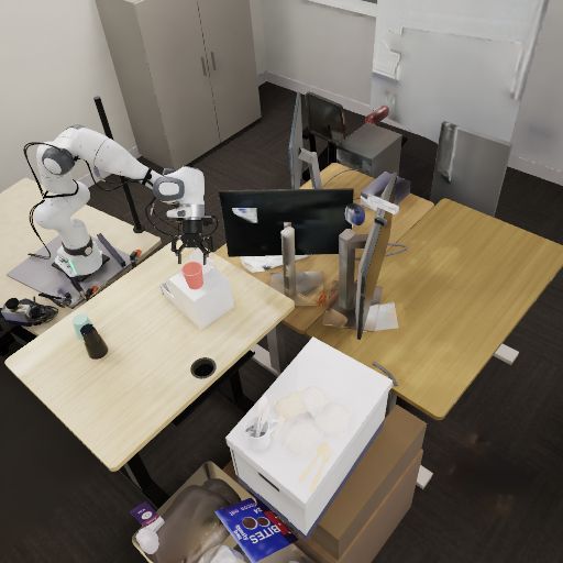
Of the coral-red cup seen at (191, 273) and the mug seen at (262, 439), the one nearer the lens is the mug.
In this image, the depth of the black cup seen at (91, 343) is roughly 2.1 m.
Of the white drawer box seen at (218, 304) and the monitor seen at (296, 131), the one nearer the lens is the white drawer box.
The depth of point (553, 478) is 2.6 m.
Of point (489, 471) and point (363, 485), the one farther from the camera is point (489, 471).
